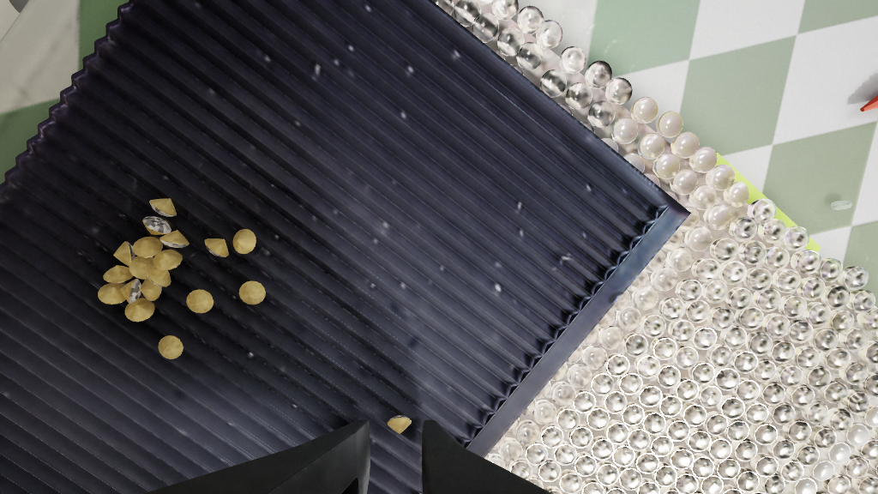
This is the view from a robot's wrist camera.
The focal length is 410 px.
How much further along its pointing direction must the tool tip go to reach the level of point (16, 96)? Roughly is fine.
Looks like 3 cm.
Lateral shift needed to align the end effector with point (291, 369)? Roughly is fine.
3 cm to the left to line up with point (291, 369).
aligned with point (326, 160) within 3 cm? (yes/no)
No.
